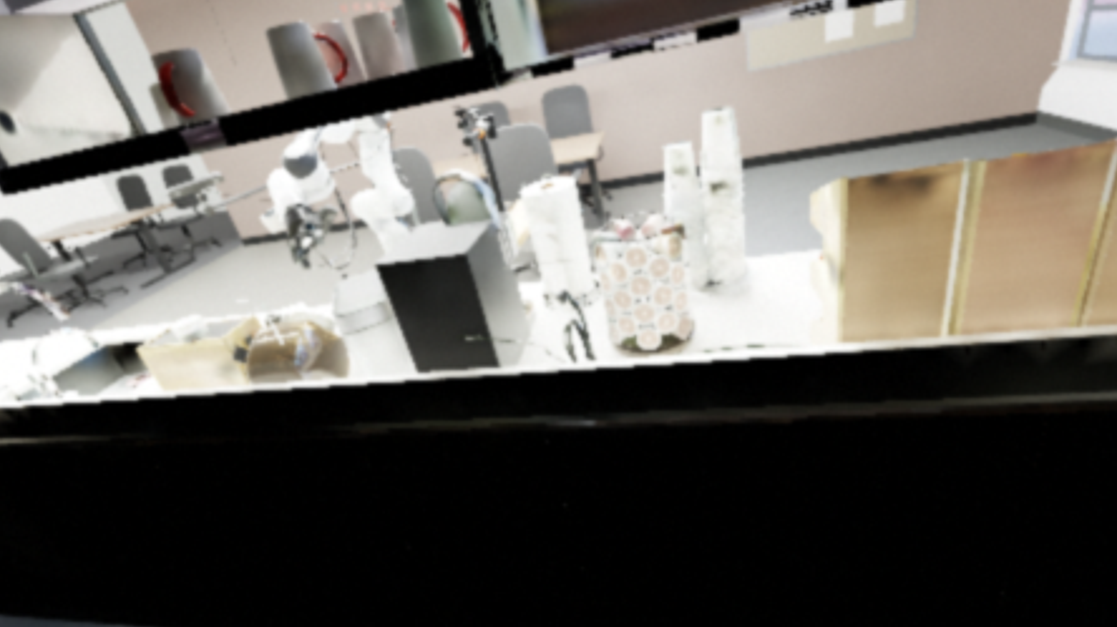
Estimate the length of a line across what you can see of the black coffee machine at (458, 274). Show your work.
Real size ≈ 28.9 cm
Edge pixels: (387, 294), (512, 260)
Apparent size = sqrt((512 - 387)^2 + (294 - 260)^2) = 130 px
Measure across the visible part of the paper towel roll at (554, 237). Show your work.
Real size ≈ 12.9 cm
Edge pixels: (533, 241), (583, 232)
Apparent size = sqrt((583 - 533)^2 + (241 - 232)^2) = 51 px
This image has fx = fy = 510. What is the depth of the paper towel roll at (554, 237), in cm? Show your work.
Distance = focal length * real size / apparent size = 510 * 12.9 / 51 = 129.0 cm
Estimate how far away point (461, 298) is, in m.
1.012
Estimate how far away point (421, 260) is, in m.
0.990
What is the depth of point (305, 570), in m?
1.423
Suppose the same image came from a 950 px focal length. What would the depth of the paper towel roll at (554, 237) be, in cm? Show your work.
Distance = focal length * real size / apparent size = 950 * 12.9 / 51 = 240.3 cm
